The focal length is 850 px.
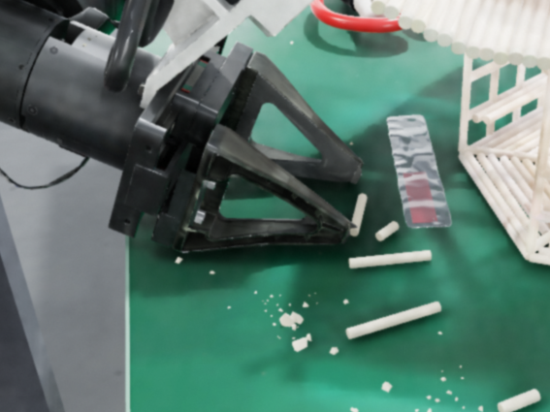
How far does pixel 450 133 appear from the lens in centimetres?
47.4

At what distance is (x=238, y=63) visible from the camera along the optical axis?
40.8 centimetres

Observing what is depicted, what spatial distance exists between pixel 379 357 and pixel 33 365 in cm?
52.4

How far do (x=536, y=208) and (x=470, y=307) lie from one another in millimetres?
51

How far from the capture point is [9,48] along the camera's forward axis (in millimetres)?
379

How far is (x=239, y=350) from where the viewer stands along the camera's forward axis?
343mm

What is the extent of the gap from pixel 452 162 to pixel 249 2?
6.29 inches

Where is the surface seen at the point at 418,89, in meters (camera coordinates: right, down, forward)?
(0.088, -0.071, 0.520)

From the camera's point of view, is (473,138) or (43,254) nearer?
(473,138)

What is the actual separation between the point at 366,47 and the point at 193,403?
32.6cm

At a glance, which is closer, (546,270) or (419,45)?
(546,270)

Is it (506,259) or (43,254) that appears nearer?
(506,259)

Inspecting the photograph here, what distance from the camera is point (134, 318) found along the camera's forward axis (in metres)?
0.364

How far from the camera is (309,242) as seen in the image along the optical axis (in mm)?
394

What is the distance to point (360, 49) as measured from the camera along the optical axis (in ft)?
1.882

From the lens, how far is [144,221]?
0.423 meters

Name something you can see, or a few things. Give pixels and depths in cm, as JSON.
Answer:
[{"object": "off-white stick", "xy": [433, 307], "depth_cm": 34.9}, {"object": "broken chopstick", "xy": [357, 212], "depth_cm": 40.8}]

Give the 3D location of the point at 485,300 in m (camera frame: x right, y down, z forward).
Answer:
(0.089, 0.040, 0.358)
